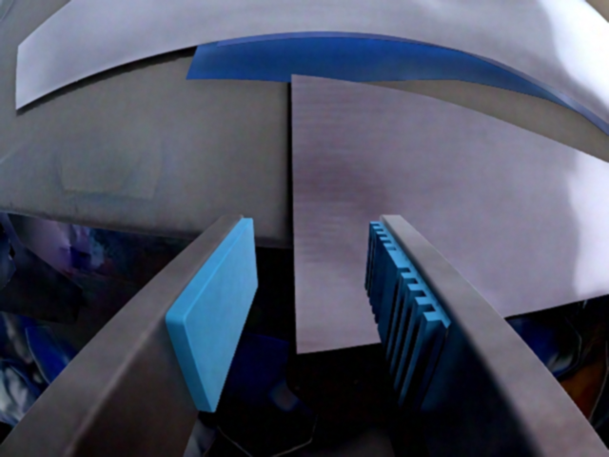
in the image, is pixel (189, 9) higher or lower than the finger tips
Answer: higher
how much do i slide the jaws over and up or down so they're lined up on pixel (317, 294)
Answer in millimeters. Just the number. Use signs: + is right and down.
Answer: (3, 33)
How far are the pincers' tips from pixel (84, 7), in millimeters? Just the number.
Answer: 200
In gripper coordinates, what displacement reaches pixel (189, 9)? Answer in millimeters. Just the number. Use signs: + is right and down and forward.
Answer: (-59, -100, 55)
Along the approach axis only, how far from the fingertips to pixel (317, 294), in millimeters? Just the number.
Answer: 32
